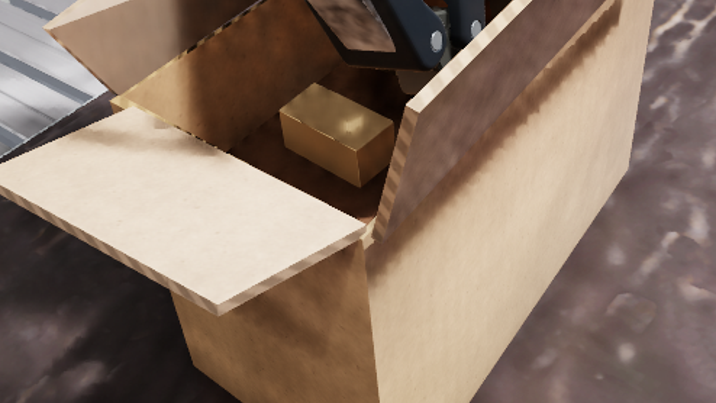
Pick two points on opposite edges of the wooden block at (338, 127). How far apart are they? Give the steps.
Actual size ≈ 2.3 cm
Opposite edges: (320, 165), (352, 101)
Apparent size = √((352 - 320)² + (165 - 101)²) = 72 px
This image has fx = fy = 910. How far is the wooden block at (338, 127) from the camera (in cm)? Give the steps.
Depth = focal length · actual size / apparent size = 910 · 2.3 / 72 = 29.1 cm
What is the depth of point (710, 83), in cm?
42.6
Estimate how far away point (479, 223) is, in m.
0.263
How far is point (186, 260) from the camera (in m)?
0.192
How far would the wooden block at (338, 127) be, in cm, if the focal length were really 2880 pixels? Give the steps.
Depth = focal length · actual size / apparent size = 2880 · 2.3 / 72 = 92.0 cm
